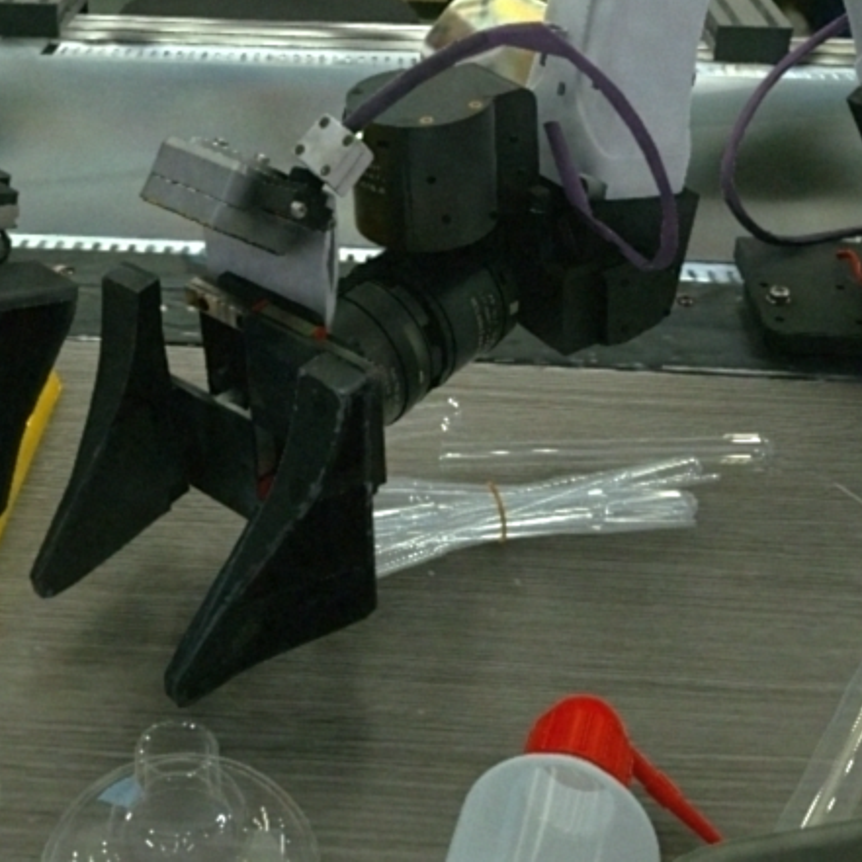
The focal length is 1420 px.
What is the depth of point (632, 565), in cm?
58.7
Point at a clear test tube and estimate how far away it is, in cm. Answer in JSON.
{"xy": [608, 454], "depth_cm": 64.1}
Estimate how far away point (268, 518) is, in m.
0.469
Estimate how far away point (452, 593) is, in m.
0.571
